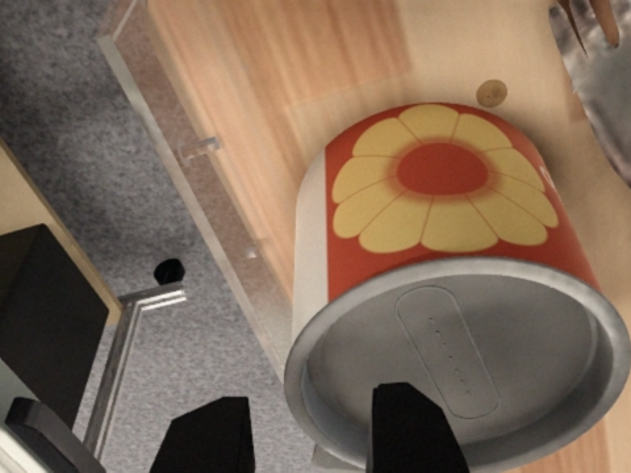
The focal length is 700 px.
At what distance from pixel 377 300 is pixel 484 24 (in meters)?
0.064

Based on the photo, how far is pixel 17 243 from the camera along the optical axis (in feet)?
2.670

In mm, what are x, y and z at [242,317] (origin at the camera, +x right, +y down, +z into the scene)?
(-111, 123, 1066)

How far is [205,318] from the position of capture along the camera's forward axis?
1.068 m

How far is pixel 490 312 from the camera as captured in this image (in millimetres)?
134

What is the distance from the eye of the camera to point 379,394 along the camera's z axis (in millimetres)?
116

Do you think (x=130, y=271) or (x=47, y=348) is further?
(x=130, y=271)

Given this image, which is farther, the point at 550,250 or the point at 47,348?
the point at 47,348

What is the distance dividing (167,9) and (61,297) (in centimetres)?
74.0

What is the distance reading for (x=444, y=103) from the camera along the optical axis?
0.159 meters

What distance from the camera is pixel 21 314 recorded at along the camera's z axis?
74.7 cm

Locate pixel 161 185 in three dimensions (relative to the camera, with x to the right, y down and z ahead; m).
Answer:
(-0.200, -0.066, 0.910)

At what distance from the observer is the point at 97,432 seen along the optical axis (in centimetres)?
77.9

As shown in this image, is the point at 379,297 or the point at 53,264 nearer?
the point at 379,297

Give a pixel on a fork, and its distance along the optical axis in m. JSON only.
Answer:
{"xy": [619, 104], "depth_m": 0.156}

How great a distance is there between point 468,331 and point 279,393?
107.9 cm

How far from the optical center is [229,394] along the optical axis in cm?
118.6

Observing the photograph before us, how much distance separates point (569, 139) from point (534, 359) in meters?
0.056
